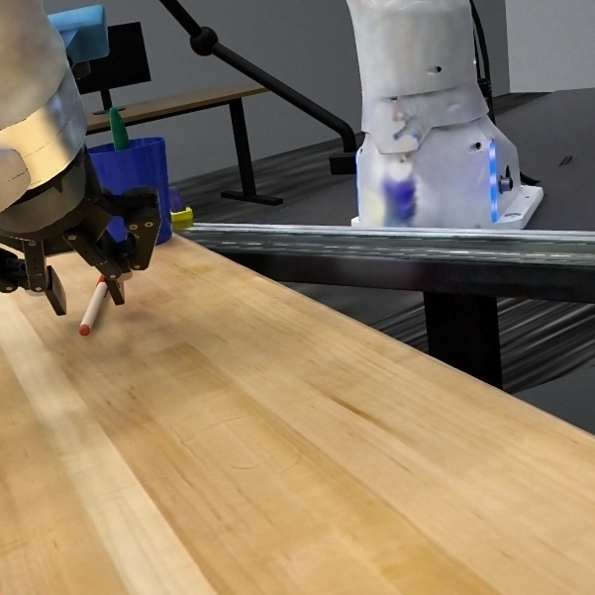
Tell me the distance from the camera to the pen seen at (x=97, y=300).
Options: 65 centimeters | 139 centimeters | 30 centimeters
65 centimeters
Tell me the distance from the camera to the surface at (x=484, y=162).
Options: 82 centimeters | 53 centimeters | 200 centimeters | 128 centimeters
82 centimeters
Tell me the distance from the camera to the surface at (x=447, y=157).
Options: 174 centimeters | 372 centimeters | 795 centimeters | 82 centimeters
82 centimeters
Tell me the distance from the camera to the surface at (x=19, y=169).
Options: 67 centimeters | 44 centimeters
44 centimeters
